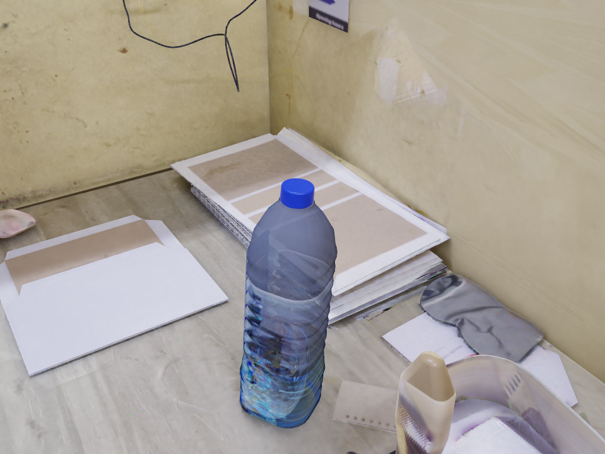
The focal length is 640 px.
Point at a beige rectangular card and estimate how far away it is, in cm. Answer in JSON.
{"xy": [357, 395], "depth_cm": 72.4}
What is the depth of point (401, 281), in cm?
87.6
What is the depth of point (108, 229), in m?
1.01
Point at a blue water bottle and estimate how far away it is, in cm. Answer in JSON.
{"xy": [289, 296], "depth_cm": 58.8}
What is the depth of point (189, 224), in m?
1.02
